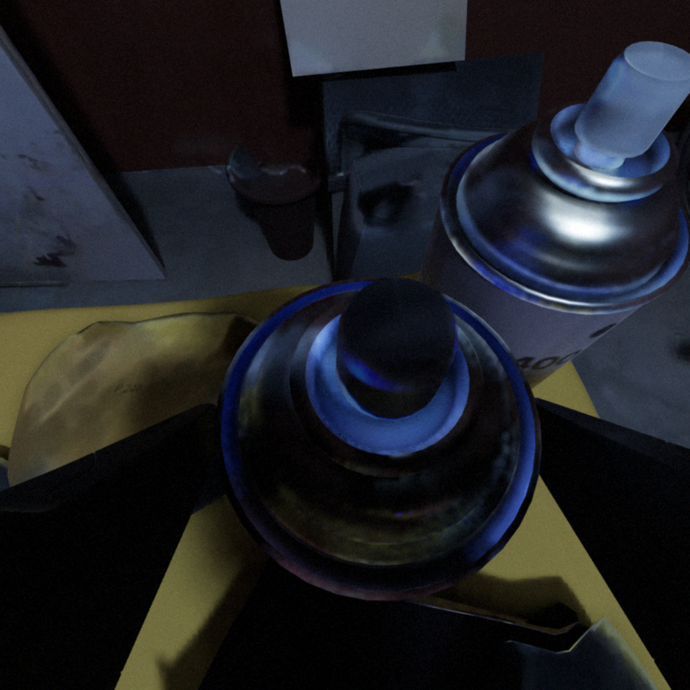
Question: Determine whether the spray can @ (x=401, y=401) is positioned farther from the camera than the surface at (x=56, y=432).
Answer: no

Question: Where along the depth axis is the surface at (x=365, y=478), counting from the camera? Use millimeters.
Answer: 61 millimeters

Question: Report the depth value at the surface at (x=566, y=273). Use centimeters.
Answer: 9.3 centimeters

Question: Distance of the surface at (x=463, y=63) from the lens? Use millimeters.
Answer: 881 millimeters

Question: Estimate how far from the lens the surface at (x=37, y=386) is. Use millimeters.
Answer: 240 millimeters

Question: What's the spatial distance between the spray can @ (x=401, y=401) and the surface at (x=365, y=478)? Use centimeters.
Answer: 1.8 centimeters

